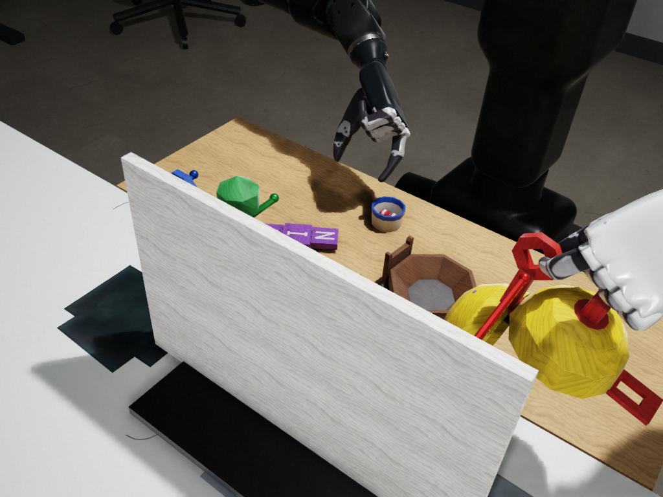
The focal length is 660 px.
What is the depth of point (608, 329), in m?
0.548
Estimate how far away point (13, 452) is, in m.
0.660
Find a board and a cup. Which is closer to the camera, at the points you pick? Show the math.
Board: at (327, 406), depth ≈ 60.1 cm
Cup: at (390, 224), depth ≈ 93.6 cm
Depths: 60.1 < 93.6
Closer: board
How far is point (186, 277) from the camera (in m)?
0.637
